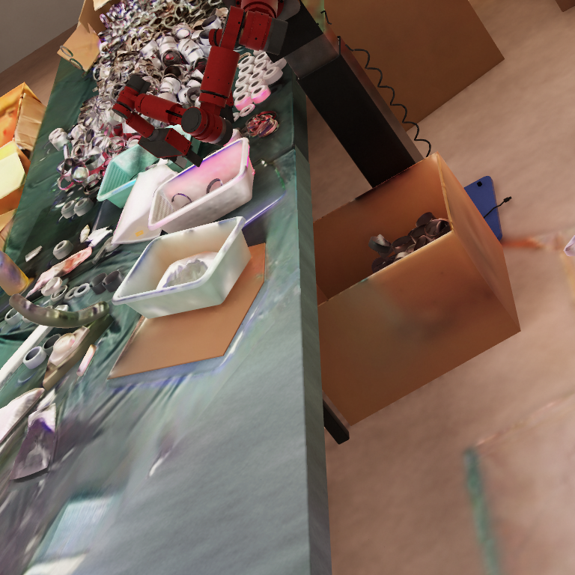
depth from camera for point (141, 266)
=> 452 cm or so.
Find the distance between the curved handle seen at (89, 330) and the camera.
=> The curved handle seen at (89, 330) sits about 460 cm away.
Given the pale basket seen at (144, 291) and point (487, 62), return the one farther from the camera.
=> Point (487, 62) sits farther back.
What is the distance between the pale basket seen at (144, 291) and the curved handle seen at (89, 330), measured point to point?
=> Close to 23 cm.
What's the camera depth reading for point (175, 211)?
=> Roughly 469 cm.
